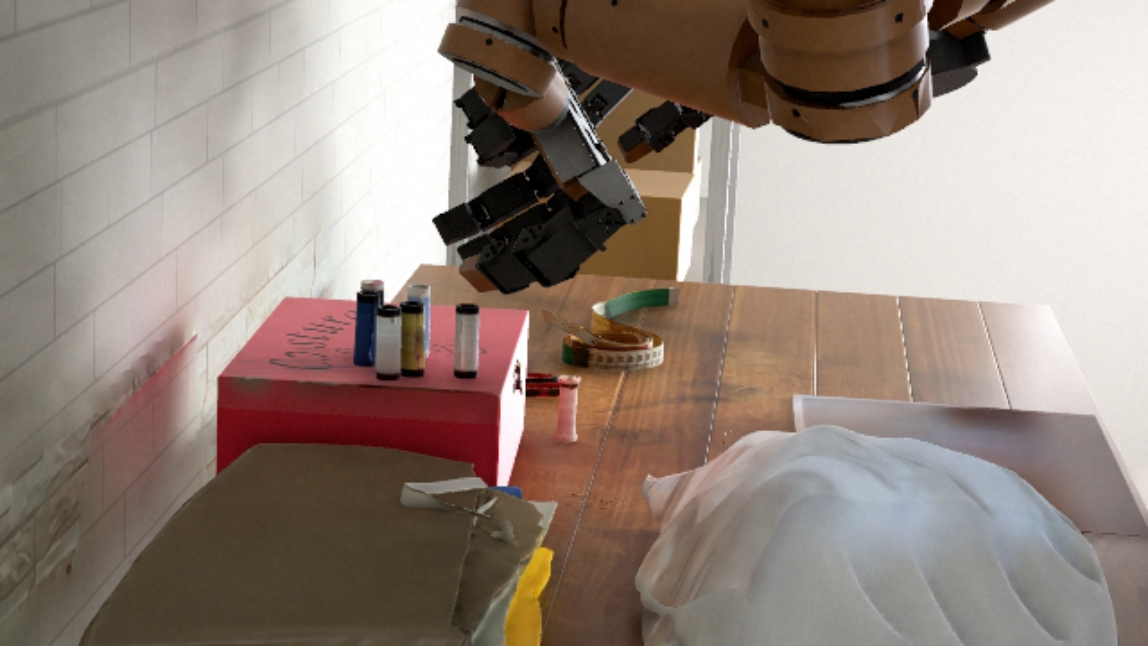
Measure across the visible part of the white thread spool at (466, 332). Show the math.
Real size ≈ 5.8 cm
Opposite edges: (466, 303), (466, 378)
Apparent size = 378 - 303 = 75 px
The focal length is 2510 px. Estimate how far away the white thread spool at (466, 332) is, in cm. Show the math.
Distance = focal length × real size / apparent size = 2510 × 5.8 / 75 = 194.1 cm
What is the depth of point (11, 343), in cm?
166.4
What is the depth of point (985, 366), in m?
2.523
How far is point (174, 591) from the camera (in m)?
1.568
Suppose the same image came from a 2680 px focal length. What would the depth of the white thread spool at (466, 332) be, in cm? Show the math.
Distance = focal length × real size / apparent size = 2680 × 5.8 / 75 = 207.3 cm
